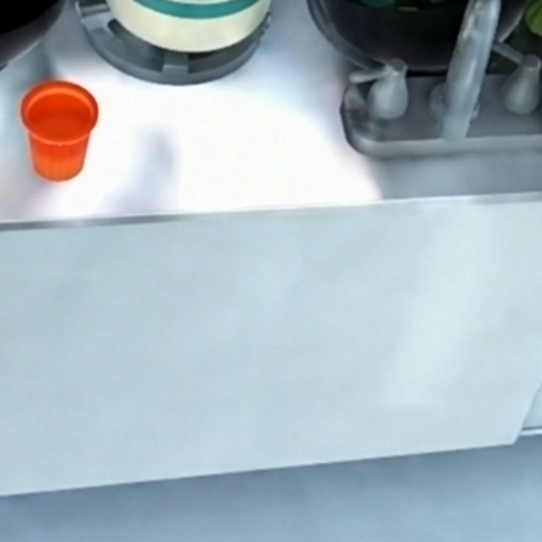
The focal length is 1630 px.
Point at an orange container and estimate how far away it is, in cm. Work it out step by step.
Pixel: (75, 109)
Edges: (52, 80), (76, 176)
Size in the image = √((76 − 52)² + (176 − 80)²) = 99 px
Physical size ≈ 6.6 cm
Distance from the camera = focal length × physical size ÷ size in the image = 1630 × 6.6 ÷ 99 = 108.7 cm
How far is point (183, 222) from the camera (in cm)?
110.5
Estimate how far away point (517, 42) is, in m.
1.262
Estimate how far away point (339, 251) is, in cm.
117.5
